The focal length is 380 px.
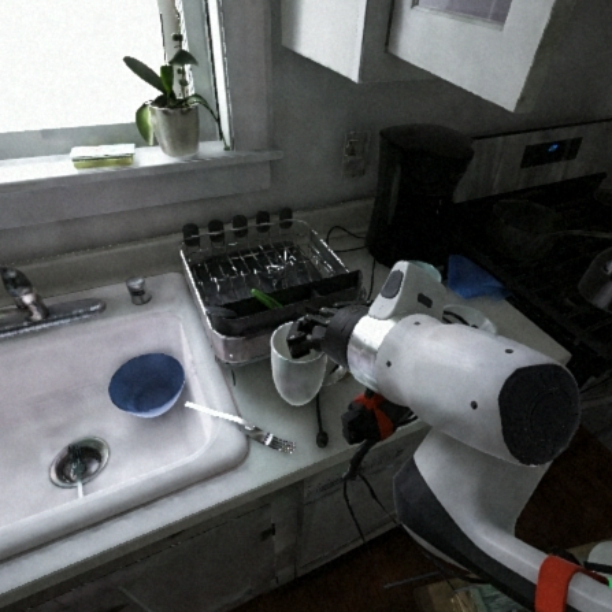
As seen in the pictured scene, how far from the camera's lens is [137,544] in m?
0.54

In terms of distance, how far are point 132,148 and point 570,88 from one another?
1.31 metres

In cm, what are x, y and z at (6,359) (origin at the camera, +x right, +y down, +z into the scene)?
(-61.3, 11.1, 79.2)

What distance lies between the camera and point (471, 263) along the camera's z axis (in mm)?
1041

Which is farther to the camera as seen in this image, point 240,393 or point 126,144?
point 126,144

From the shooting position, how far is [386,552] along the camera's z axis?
131.0 centimetres

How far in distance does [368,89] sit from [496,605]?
1.07 m

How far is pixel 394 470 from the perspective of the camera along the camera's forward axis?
0.86 metres

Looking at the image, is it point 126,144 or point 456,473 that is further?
point 126,144

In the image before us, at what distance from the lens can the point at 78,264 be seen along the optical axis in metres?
0.91

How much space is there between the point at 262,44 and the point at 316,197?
395 mm

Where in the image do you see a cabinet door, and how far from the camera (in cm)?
[230, 575], 94.5 cm

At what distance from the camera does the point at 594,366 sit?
0.81m

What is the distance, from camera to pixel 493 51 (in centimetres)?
37.5

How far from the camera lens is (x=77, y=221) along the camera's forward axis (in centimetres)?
87.7

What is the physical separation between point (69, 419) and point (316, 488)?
0.59 metres

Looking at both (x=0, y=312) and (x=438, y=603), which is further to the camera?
(x=0, y=312)

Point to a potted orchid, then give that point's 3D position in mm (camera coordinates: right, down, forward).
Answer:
[167,125], at (-280, -365, 797)

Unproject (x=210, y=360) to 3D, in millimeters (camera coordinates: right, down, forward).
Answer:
(-189, 111, 758)

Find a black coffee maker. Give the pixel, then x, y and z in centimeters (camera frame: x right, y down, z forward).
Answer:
(427, 177), at (27.6, -28.8, 86.4)
